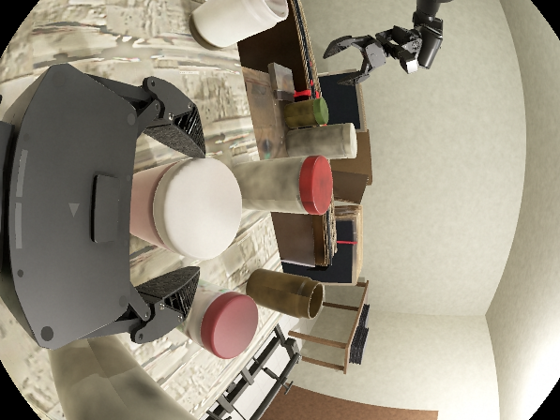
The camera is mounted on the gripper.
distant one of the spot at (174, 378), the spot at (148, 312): The spot at (174, 378).
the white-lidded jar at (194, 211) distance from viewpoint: 17.7 centimeters.
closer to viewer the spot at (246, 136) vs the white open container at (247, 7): The white open container at (247, 7).
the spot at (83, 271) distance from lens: 4.7 centimeters.
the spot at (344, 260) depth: 166.3 centimeters.
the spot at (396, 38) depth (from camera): 41.9 centimeters.
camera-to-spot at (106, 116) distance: 5.2 centimeters.
